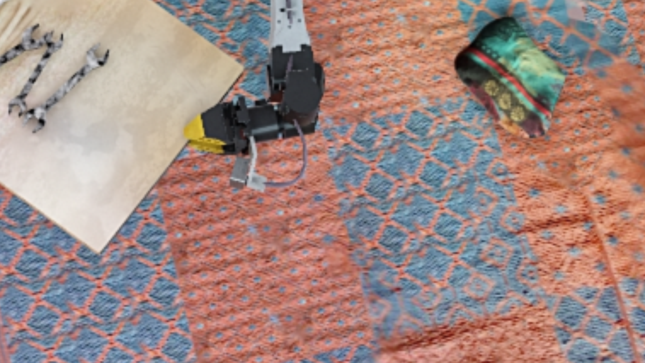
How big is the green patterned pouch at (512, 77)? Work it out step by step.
Physical span ≈ 21.1 cm
Endpoints: (475, 37), (551, 119)
Apparent span = √((551 - 475)² + (119 - 37)²) = 112 px
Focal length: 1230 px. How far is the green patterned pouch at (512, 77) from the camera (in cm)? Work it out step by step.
Distance = focal length · physical span / apparent span = 1230 · 21.1 / 112 = 231.7 cm
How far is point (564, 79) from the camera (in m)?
2.30
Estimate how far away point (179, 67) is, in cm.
191.7
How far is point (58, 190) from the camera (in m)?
1.85
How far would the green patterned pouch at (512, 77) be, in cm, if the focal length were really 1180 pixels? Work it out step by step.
Distance = focal length · physical span / apparent span = 1180 · 21.1 / 112 = 222.3 cm
